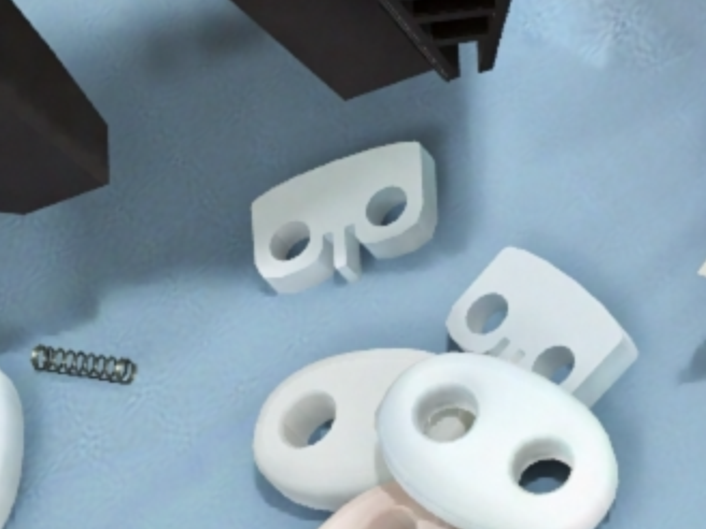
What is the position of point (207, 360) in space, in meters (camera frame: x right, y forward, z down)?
(-0.014, 0.572, 0.009)

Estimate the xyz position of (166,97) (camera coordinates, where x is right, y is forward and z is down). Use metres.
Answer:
(-0.018, 0.592, -0.016)

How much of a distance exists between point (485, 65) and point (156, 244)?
62 millimetres

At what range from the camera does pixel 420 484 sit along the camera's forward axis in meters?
0.54

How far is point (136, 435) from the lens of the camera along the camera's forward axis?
1.876 feet

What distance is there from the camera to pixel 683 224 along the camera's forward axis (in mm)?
552

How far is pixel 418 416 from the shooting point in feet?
1.78

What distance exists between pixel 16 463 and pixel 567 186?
59 mm

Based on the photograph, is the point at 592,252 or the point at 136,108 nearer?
the point at 592,252

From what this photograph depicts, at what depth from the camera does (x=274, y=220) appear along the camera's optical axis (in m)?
0.57

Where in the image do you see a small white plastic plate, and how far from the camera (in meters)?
(283, 216), 0.573 meters

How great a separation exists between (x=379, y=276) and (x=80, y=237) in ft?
0.12

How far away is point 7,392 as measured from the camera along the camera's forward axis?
1.894 ft

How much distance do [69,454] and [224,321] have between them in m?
0.02

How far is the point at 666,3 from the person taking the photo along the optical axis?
0.56 meters

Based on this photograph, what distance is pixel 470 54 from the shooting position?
0.58 m
